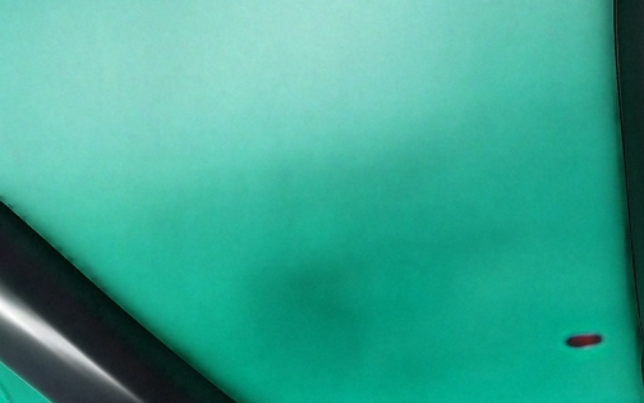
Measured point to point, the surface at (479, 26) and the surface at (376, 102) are 0.026 m apart.
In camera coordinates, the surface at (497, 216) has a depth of 0.128 m.
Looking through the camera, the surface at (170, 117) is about 0.116 m away.
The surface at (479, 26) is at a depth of 0.110 m.
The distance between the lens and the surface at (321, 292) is 0.136 m.
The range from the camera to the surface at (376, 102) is 0.116 m.
